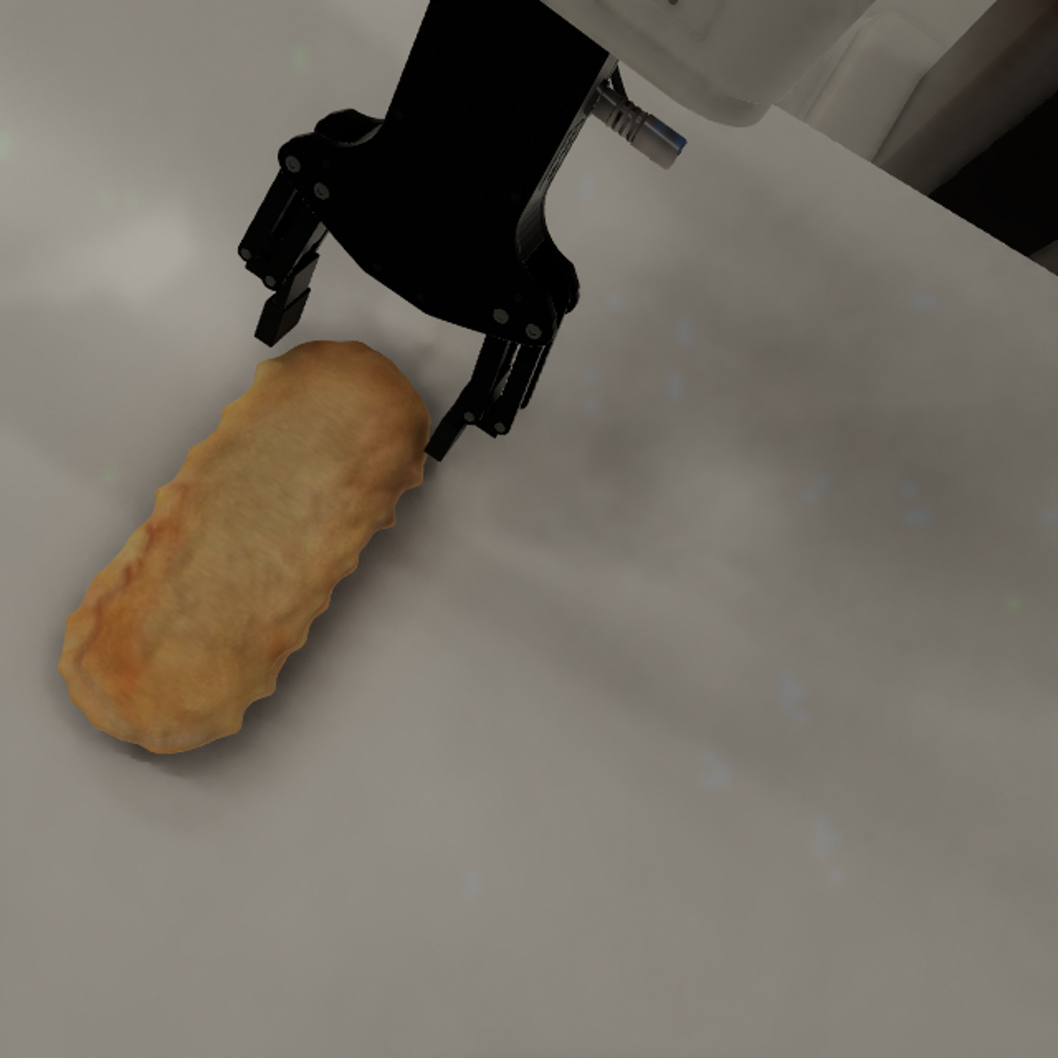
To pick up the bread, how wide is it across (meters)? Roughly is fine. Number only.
0.07
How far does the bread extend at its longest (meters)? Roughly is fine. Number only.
0.15
